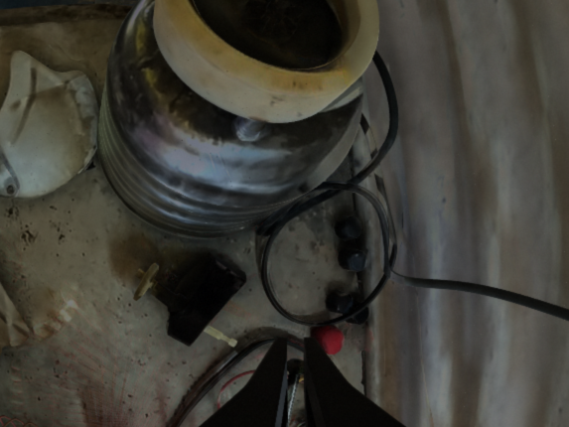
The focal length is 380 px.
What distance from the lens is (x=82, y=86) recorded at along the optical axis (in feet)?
0.875

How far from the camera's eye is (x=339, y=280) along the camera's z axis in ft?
1.160

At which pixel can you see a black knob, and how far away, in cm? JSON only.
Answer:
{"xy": [344, 231], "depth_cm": 34.2}

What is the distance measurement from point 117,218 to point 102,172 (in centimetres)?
3.9

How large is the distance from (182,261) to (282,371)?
0.236 m

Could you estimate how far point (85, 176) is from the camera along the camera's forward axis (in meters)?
0.276

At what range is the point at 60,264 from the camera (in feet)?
0.868

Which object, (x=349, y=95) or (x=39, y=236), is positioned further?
(x=39, y=236)

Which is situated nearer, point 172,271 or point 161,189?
point 161,189

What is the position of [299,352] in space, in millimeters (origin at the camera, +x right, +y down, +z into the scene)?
(13, 127, 335)

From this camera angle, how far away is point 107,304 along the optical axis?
27.7cm

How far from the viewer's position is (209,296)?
0.271 meters

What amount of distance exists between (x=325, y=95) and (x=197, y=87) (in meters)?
0.052

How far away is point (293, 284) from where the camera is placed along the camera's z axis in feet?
1.104

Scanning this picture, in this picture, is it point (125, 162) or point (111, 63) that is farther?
point (125, 162)

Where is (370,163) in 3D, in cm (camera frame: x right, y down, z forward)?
(5.6, -3.3, 24.1)

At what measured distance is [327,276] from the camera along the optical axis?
0.349m

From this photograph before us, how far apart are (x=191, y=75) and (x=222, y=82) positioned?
0.016 meters

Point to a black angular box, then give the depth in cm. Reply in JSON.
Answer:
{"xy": [199, 305], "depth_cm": 26.0}
